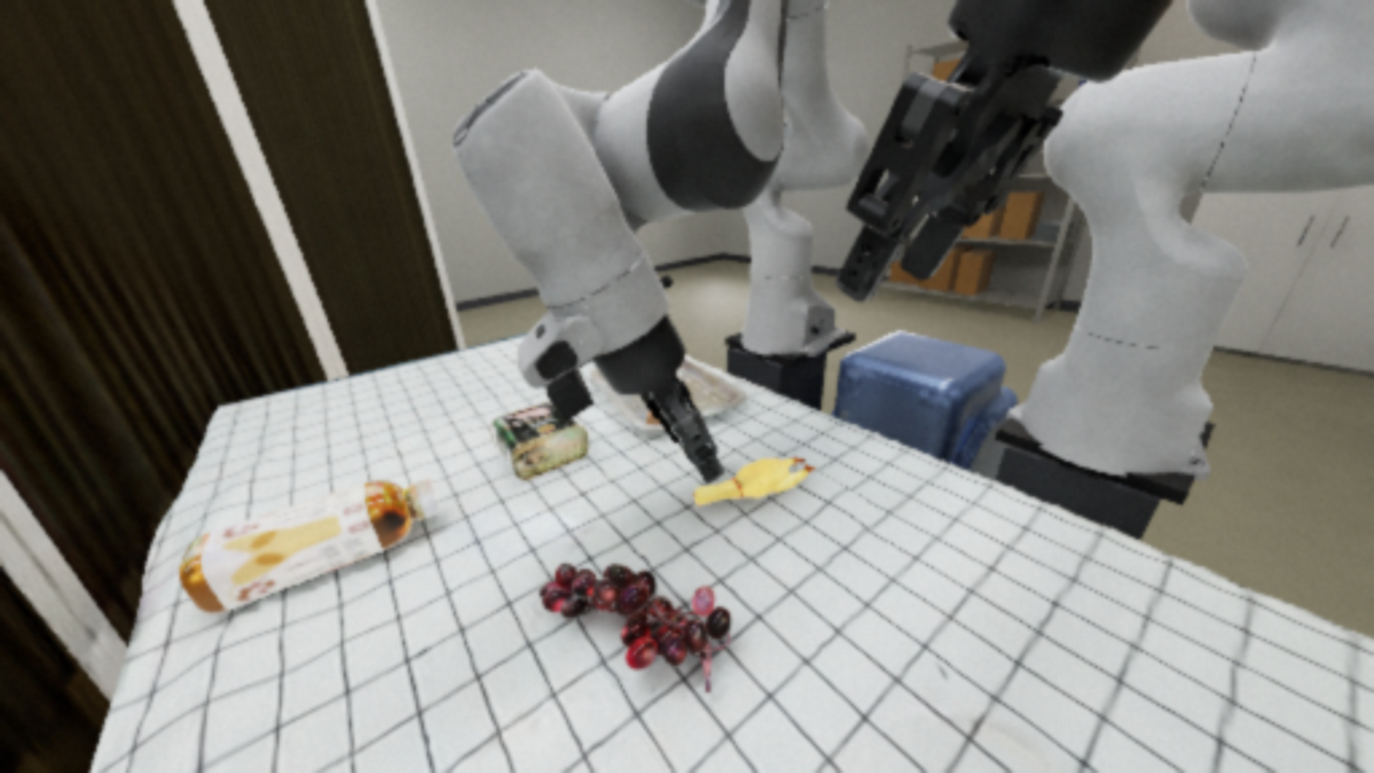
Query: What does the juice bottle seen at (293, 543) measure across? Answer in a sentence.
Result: A gripper closing on the juice bottle seen at (293, 543) needs an opening of about 65 mm.
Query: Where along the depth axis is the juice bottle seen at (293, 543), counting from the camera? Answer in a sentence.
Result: Measured from the camera, the juice bottle seen at (293, 543) is 388 mm away.
